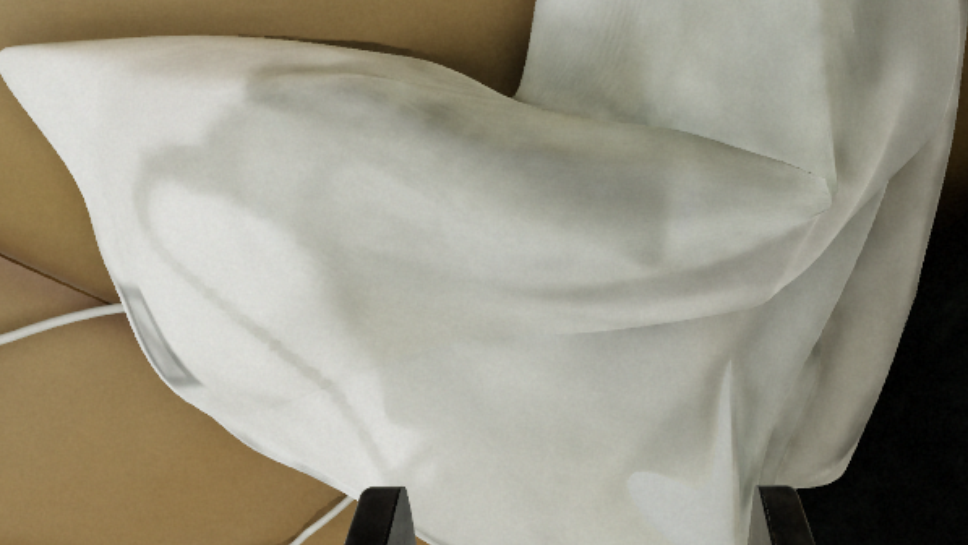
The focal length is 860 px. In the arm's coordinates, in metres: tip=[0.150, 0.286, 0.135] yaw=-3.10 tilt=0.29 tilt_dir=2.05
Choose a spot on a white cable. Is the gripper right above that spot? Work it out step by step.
White cable: at (341, 506)
Going straight down, the gripper lands at: (554, 313)
Error right in the image ≈ -0.100 m
Error up in the image ≈ -0.219 m
Image right, in the arm's axes = (cos(yaw), sin(yaw)) = (cos(-3.10), sin(-3.10)) = (-0.999, -0.042)
Image up, in the arm's axes = (-sin(yaw), cos(yaw)) = (0.042, -0.999)
Move = error right · image right + error up · image up = -0.100 · (-0.999, -0.042) + (-0.219) · (0.042, -0.999) = (0.091, 0.223) m
New position = tip + move = (0.150, 0.286) + (0.091, 0.223) = (0.241, 0.509) m
Distance to move = √(0.091² + 0.223²) = 0.241 m
Lined up (within 0.02 m)? 0.241 ≥ 0.02, so no
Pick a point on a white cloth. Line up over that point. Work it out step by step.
White cloth: at (592, 312)
Going straight down, the gripper lands at: (554, 313)
Error right in the image ≈ 0.008 m
Error up in the image ≈ 0.005 m
Image right, in the arm's axes = (cos(yaw), sin(yaw)) = (cos(-3.10), sin(-3.10)) = (-0.999, -0.042)
Image up, in the arm's axes = (-sin(yaw), cos(yaw)) = (0.042, -0.999)
Move = error right · image right + error up · image up = 0.008 · (-0.999, -0.042) + 0.005 · (0.042, -0.999) = (-0.008, -0.005) m
New position = tip + move = (0.150, 0.286) + (-0.008, -0.005) = (0.142, 0.281) m
Distance to move = √((-0.008)² + (-0.005)²) = 0.009 m
Lined up already (within 0.02 m)? 0.009 < 0.02, so yes
